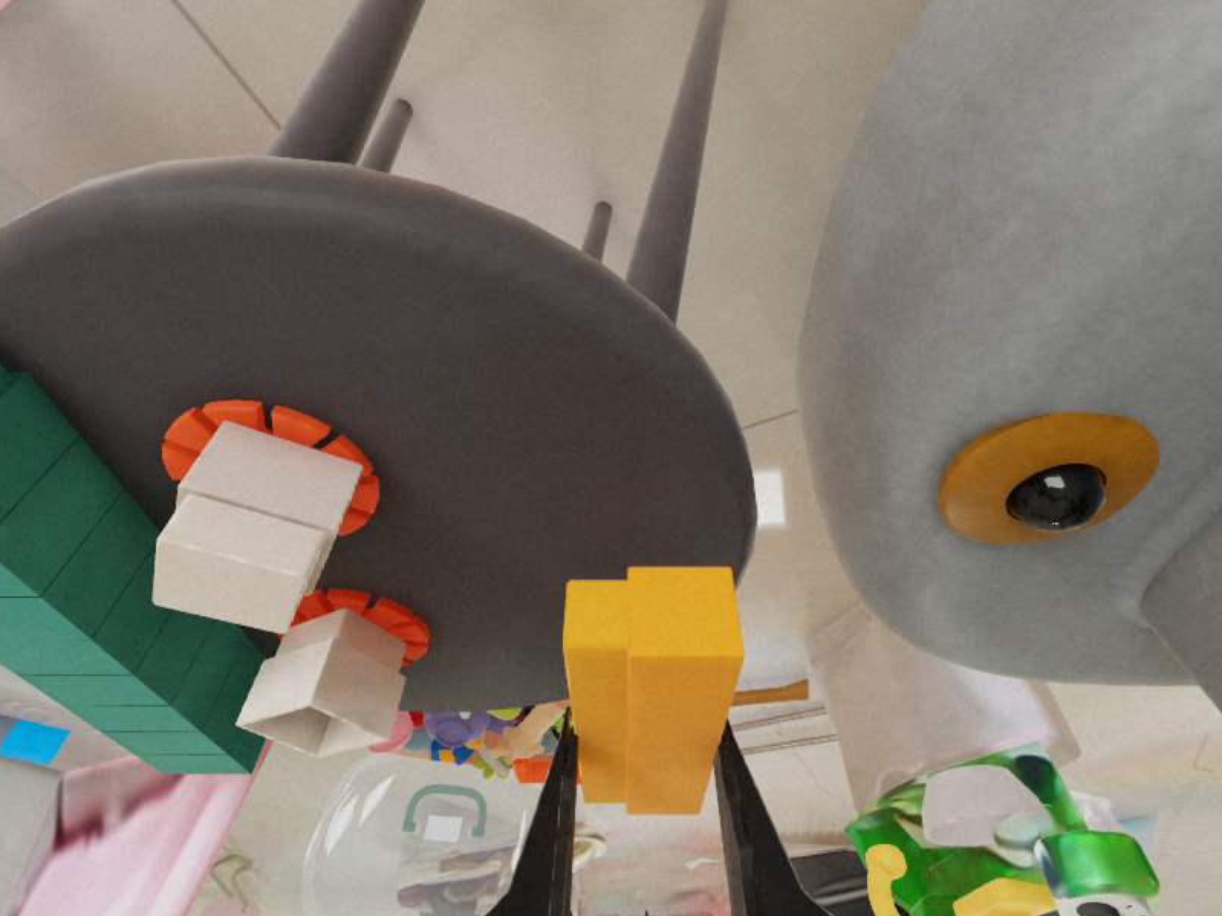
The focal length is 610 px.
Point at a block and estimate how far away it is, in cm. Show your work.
Position in the image: (234, 508)
Edge pixels: (214, 618), (286, 440)
Span in pixels = √((286 - 214)² + (618 - 440)²) = 192 px
True span ≈ 2.8 cm
Distance = focal length · true span / span in pixels = 610 · 2.8 / 192 = 8.9 cm
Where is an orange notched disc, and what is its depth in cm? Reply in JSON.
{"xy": [196, 428], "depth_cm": 9.3}
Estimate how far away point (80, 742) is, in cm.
37.4
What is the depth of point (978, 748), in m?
0.683
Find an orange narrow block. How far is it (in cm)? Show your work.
Position in the image: (672, 669)
Edge pixels: (568, 691), (733, 691)
Span in pixels = 733 - 568 = 165 px
True span ≈ 2.2 cm
Distance = focal length · true span / span in pixels = 610 · 2.2 / 165 = 8.1 cm
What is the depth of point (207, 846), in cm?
35.1
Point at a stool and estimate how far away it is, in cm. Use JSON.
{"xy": [487, 432], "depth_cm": 9.7}
